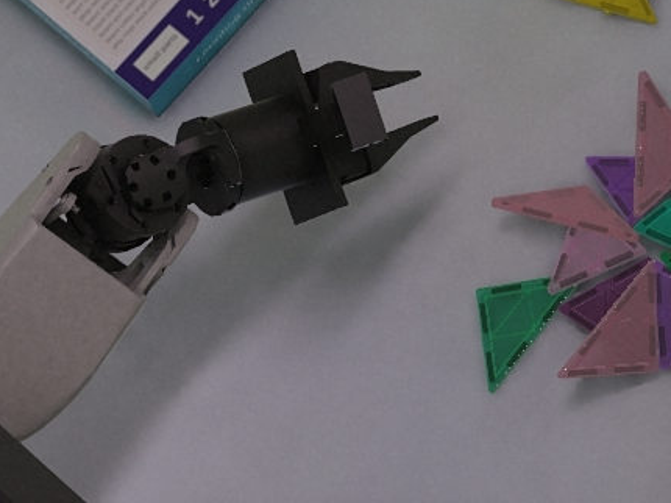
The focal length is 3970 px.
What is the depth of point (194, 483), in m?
2.604
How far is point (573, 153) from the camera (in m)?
2.627
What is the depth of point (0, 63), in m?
2.746
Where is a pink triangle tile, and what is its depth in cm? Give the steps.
Location: (657, 130)
Opposite edges: (652, 81), (652, 204)
Apparent size = 204 - 81 = 123 px
True size ~ 8.4 cm
Distance = focal length * true size / apparent size = 3970 * 8.4 / 123 = 271.1 cm
